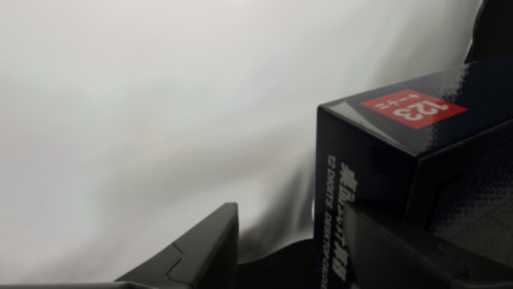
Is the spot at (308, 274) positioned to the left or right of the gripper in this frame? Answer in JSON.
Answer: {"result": "right"}
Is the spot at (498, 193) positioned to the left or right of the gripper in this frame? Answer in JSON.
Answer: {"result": "right"}
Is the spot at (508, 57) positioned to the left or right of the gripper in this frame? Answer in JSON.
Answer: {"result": "right"}
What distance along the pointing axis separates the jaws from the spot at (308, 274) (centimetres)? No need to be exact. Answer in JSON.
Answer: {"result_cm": 15}
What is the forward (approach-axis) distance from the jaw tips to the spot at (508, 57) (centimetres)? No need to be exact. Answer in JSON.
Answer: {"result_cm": 5}
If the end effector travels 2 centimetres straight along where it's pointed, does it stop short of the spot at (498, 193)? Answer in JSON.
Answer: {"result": false}
